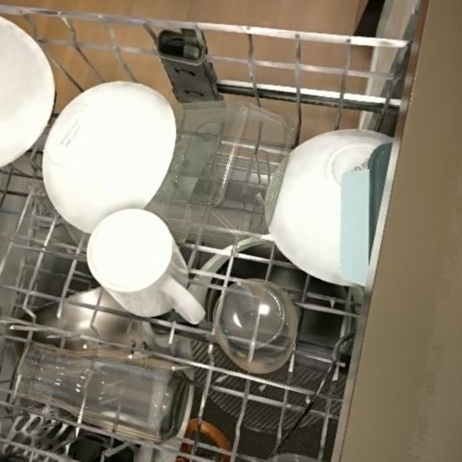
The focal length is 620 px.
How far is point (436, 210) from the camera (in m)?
0.323
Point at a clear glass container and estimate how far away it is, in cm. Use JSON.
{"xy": [258, 324], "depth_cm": 50.6}
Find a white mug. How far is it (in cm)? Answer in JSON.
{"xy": [130, 267], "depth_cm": 56.9}
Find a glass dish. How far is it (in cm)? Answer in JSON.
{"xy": [219, 204], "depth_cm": 55.1}
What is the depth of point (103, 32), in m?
1.401
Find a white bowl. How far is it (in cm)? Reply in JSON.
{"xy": [2, 96], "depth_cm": 65.8}
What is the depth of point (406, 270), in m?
0.321
